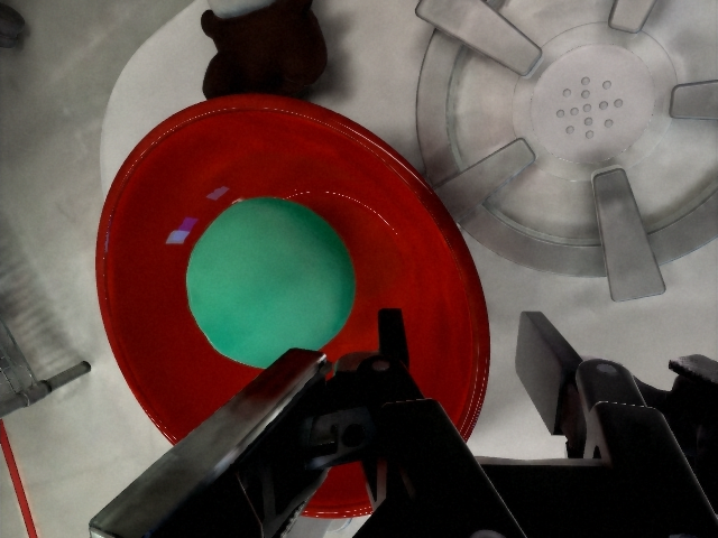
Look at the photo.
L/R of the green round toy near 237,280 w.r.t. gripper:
left
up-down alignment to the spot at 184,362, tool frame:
0.04 meters down
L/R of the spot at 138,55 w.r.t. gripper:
left
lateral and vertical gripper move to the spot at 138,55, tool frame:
0.15 meters left, then 0.10 meters up
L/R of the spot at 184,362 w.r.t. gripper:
left
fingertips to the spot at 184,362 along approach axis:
0.05 meters
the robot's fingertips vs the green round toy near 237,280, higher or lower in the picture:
lower
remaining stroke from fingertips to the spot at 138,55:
0.13 meters
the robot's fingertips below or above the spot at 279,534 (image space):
above
